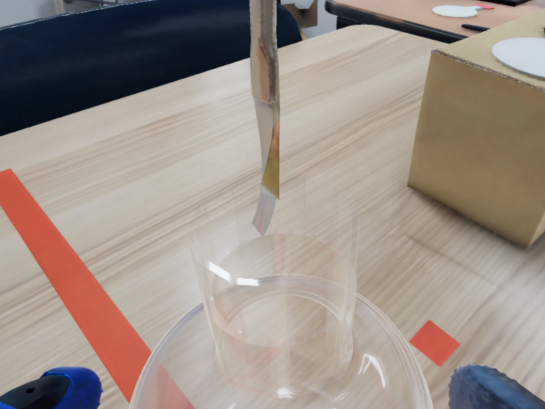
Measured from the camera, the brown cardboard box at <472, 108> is two hundred forty-eight millimetres away.
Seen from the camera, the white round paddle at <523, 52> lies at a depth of two hundred forty-five millimetres.
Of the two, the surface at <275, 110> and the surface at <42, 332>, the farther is the surface at <42, 332>.
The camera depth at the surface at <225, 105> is four hundred forty-five millimetres.
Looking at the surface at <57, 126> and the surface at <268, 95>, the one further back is the surface at <57, 126>.
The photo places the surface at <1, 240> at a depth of three hundred millimetres.
